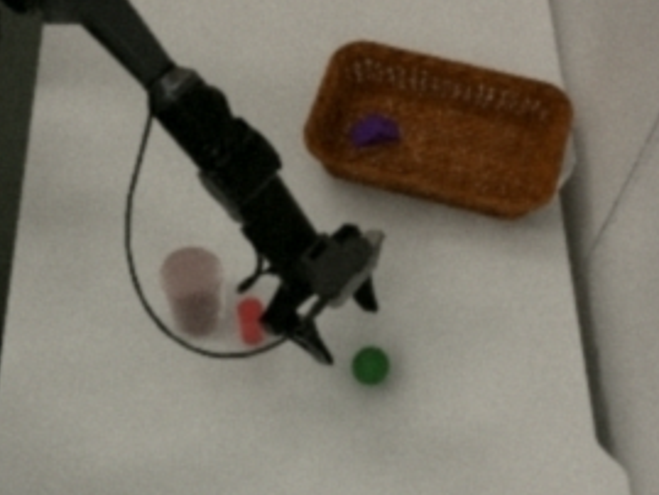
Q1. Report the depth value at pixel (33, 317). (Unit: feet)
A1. 4ft

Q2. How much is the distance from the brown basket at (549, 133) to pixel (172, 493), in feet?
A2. 2ft

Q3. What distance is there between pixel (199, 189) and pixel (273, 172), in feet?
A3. 1ft

